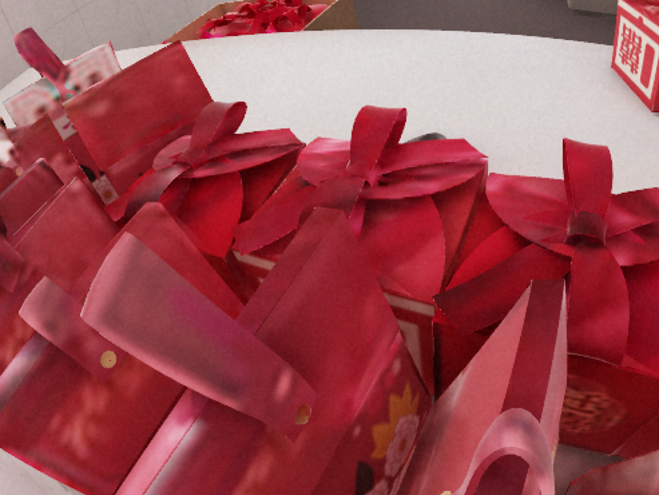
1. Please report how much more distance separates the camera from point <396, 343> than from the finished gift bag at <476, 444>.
In this image, point <396, 343> is behind the finished gift bag at <476, 444> by roughly 0.074 meters.
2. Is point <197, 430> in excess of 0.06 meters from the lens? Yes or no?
yes
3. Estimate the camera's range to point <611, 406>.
Measured from the camera, point <611, 406> is 0.148 meters away.
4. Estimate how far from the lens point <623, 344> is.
From where the picture was taken, point <623, 344> is about 0.113 meters away.
